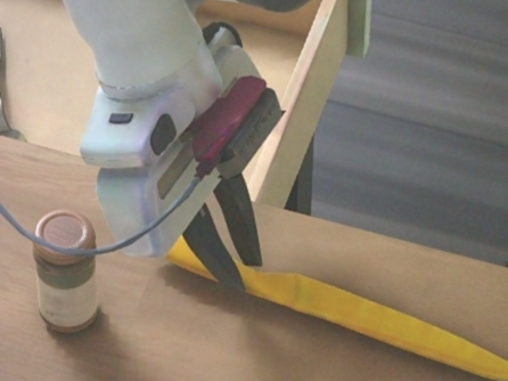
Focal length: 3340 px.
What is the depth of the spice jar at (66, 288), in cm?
266.1
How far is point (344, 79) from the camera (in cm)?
407.9
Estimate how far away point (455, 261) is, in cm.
276.3
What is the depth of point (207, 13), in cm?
316.4
